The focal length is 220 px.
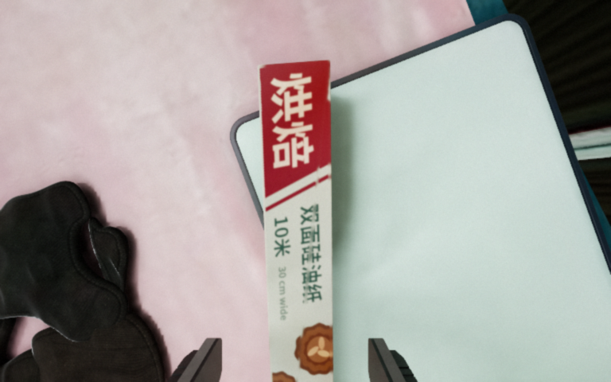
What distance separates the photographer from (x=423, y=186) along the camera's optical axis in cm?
16.5

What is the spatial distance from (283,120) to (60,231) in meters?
0.18

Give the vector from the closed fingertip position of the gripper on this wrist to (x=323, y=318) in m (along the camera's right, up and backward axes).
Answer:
(0.016, 0.012, -0.010)

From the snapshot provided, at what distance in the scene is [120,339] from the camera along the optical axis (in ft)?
0.54

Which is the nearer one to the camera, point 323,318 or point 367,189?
point 323,318

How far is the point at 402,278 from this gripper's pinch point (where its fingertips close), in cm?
9.4

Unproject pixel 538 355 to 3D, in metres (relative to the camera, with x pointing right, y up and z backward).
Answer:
(0.173, -0.122, -0.165)

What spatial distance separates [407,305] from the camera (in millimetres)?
166

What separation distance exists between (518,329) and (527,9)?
0.54m

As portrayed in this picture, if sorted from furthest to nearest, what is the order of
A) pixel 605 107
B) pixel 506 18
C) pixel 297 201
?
pixel 605 107, pixel 506 18, pixel 297 201

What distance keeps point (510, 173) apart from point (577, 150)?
0.34 m

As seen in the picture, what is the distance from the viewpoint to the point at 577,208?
163 mm

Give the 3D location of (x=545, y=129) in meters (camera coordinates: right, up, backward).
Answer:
(0.175, 0.045, -0.162)

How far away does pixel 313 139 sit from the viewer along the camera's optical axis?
12.5 cm

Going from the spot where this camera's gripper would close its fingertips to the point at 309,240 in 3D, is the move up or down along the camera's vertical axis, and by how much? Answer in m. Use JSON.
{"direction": "up", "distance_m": 0.057}

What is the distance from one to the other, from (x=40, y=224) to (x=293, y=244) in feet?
0.63

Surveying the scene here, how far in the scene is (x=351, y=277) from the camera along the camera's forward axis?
0.547ft

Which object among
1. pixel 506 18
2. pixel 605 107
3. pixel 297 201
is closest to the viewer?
pixel 297 201

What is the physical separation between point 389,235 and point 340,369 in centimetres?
10.8

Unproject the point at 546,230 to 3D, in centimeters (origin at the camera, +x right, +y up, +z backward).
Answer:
(17.8, -2.9, -16.4)

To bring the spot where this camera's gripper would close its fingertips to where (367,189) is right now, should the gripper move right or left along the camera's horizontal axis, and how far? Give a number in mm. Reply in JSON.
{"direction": "right", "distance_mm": 51}

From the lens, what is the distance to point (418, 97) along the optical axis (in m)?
0.16

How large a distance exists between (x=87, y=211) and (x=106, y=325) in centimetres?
8.7

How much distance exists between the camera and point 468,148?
0.16 meters

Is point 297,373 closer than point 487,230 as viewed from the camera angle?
Yes

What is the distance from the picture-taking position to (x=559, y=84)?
36.0 cm
